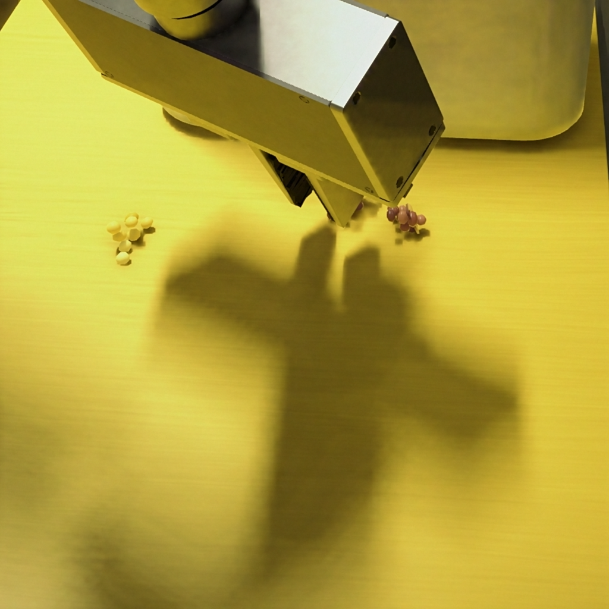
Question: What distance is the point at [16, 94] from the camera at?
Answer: ~911 mm

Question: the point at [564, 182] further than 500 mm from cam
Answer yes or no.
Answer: Yes

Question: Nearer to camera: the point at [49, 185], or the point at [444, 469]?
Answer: The point at [444, 469]

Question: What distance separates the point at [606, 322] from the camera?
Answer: ~771 mm

